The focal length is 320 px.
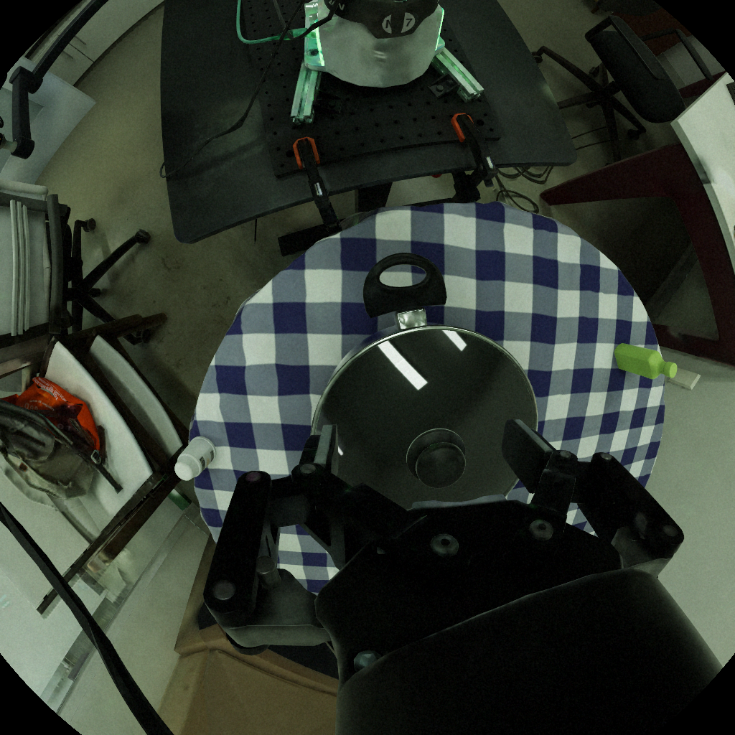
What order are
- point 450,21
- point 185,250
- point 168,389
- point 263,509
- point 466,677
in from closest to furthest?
point 466,677 < point 263,509 < point 450,21 < point 185,250 < point 168,389

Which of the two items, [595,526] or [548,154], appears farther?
[548,154]

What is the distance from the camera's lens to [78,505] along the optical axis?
68.8 centimetres

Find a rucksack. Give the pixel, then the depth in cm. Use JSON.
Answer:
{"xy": [26, 436], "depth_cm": 44.3}

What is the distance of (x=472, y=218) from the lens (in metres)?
0.370

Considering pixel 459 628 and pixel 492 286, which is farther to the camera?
pixel 492 286

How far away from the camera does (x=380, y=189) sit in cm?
59.3

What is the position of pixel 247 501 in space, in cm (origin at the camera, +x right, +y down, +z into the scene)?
(-3.7, 4.1, 8.8)

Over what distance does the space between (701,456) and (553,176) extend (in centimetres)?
117.1

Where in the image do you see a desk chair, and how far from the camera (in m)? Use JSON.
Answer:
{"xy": [602, 99], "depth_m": 0.766}

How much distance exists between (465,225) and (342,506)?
38.7 cm

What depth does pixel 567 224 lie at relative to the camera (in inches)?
41.97

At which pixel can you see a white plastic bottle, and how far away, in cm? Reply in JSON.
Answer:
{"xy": [194, 460], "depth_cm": 37.5}

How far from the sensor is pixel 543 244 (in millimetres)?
379

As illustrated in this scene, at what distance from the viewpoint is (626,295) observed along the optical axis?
1.301ft

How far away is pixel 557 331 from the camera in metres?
0.407

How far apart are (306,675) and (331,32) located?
4.238 feet

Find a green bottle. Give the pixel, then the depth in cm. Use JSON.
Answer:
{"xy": [624, 354], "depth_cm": 39.2}

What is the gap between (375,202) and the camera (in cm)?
67.9

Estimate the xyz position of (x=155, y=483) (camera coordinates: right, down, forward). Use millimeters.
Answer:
(-480, 263, 584)

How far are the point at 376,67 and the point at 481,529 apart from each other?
0.426 m
